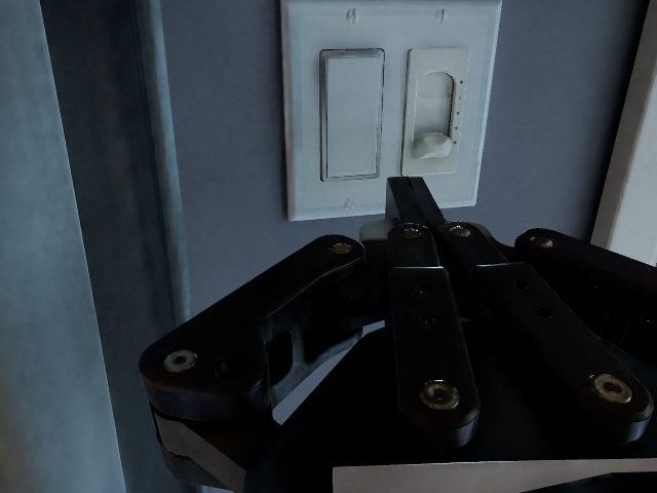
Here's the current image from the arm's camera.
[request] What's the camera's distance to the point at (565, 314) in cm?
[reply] approximately 9 cm
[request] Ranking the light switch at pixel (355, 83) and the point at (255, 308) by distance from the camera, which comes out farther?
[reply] the light switch at pixel (355, 83)
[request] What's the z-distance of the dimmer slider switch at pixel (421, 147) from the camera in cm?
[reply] approximately 27 cm
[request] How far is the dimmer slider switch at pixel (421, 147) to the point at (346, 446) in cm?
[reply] approximately 22 cm
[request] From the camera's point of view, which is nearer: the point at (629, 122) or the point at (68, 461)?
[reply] the point at (68, 461)
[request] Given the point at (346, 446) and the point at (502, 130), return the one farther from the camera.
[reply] the point at (502, 130)
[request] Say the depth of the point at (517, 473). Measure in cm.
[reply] approximately 6 cm
